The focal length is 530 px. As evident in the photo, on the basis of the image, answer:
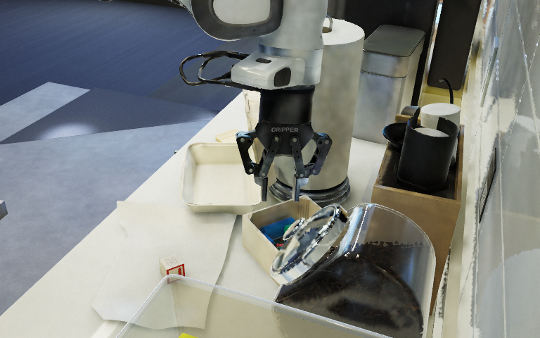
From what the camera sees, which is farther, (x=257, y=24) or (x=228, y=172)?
(x=228, y=172)

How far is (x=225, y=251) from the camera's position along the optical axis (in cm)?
88.8

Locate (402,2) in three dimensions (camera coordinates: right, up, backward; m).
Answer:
(0.330, 0.414, -1.323)

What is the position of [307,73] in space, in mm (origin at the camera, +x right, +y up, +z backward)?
(49, 124, -695)

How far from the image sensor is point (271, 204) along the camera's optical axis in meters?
1.028

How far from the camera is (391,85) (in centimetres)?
118.1

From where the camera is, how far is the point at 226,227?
37.11 inches

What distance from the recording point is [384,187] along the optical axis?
0.717 m

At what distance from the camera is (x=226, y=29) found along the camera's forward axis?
2.119 feet

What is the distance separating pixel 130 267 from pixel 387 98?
0.675 meters

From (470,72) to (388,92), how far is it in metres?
0.348

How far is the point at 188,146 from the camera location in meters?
1.132

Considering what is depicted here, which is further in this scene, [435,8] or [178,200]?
[435,8]

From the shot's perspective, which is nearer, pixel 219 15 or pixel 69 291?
pixel 219 15

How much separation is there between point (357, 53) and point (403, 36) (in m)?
0.440

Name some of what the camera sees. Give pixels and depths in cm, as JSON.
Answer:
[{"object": "black cylinder", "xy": [430, 168], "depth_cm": 70.6}]

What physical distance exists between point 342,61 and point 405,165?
0.778 ft

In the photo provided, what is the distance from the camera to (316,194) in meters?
1.007
